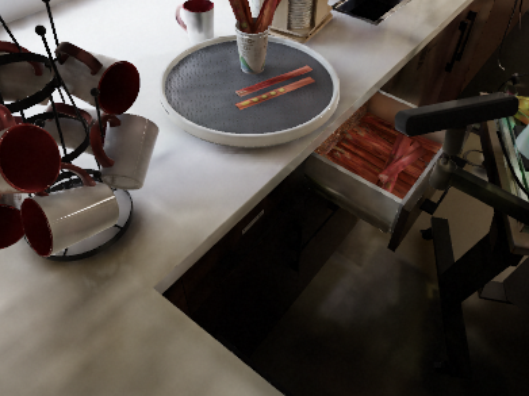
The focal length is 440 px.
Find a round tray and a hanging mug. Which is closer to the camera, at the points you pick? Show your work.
Round tray: at (204, 72), depth: about 114.4 cm
Hanging mug: at (110, 80), depth: about 73.6 cm
Depths: 73.6 < 114.4
Answer: hanging mug
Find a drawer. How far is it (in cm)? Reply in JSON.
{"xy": [360, 189], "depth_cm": 102.9}
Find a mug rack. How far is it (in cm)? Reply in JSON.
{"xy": [38, 96], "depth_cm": 58.3}
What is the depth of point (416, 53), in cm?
136.2
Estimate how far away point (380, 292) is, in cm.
168.9
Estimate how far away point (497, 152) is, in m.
1.203
